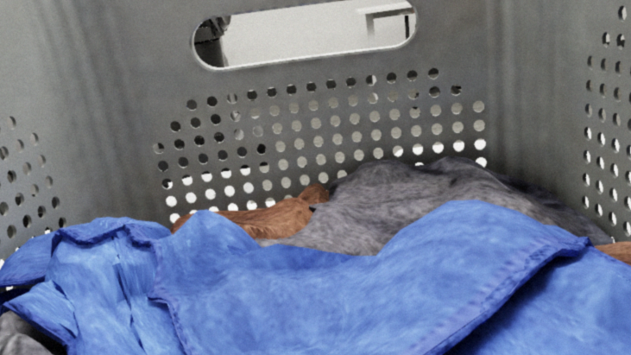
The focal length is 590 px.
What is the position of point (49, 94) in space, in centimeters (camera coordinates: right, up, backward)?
(-12.3, 3.8, -27.0)

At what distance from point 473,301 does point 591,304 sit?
26 millimetres

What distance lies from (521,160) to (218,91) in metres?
0.157

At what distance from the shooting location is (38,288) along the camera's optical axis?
17.7 centimetres

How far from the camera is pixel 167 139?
30.5cm

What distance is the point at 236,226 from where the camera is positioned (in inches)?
7.53

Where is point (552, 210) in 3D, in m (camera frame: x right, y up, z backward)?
(0.101, -0.014, -0.249)

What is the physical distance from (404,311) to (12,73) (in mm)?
198

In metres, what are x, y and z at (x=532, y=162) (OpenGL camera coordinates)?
(0.106, 0.007, -0.288)

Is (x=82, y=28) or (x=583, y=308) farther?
(x=82, y=28)

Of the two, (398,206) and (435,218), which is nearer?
(435,218)

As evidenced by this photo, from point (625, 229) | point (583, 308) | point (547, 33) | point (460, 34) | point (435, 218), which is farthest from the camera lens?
point (460, 34)

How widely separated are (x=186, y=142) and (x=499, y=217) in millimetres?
188

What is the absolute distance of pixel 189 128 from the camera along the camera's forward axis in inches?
12.01

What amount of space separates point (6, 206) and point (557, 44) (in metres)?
0.243

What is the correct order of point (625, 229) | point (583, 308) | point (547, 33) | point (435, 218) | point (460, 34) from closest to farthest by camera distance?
point (583, 308) → point (435, 218) → point (625, 229) → point (547, 33) → point (460, 34)

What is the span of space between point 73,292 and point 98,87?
14.1 cm

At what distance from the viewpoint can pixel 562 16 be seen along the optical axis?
251mm

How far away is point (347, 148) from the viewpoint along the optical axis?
308mm

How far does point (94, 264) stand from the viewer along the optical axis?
0.187 meters

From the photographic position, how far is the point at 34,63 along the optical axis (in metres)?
0.263

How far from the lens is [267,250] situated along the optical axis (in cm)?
18.8

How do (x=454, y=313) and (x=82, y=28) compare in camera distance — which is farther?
(x=82, y=28)
